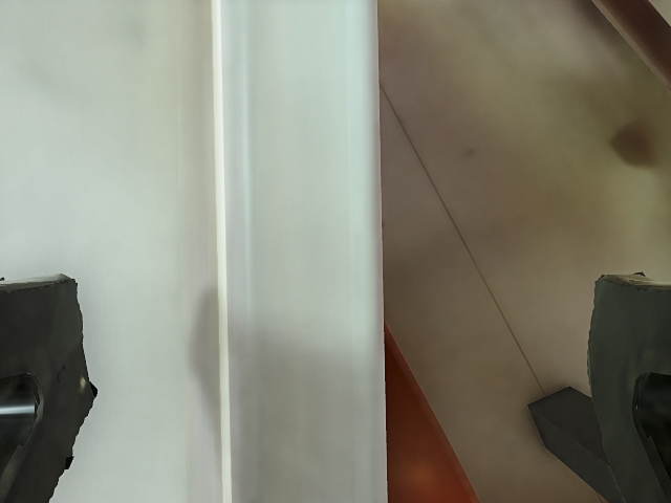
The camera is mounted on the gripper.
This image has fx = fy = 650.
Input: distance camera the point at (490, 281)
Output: 618 mm
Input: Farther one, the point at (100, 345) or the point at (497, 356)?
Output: the point at (497, 356)
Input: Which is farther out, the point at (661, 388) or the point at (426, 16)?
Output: the point at (426, 16)
